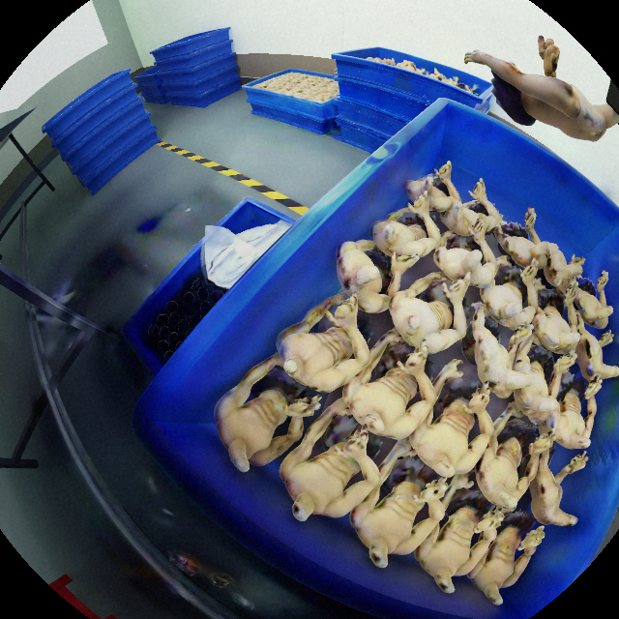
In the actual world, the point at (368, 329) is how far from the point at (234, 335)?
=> 13.5 cm.
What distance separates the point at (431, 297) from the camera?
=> 27.9 cm.
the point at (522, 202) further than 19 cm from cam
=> Yep.
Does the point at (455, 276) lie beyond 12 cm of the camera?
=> Yep.
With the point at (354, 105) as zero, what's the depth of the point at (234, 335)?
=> -73.6 cm.
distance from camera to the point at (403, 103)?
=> 79.2 cm.
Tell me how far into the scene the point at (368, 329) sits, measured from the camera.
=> 26.2 cm.
